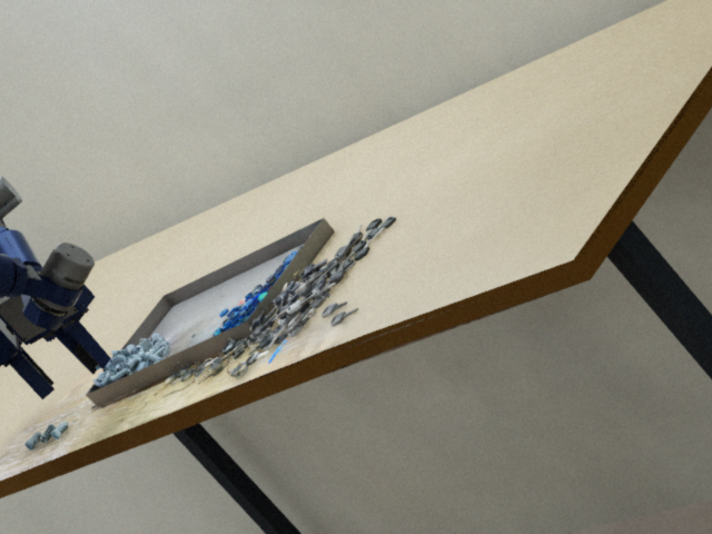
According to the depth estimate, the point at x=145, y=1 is 4.76 metres from the camera.
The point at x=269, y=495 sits 5.69 metres from the camera.
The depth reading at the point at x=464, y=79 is 4.44 metres.
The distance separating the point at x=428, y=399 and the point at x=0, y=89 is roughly 1.02 metres.
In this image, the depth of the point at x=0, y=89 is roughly 5.19 metres.
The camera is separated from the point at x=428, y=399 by 5.13 metres.
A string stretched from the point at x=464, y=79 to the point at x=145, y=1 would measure 0.65 metres.
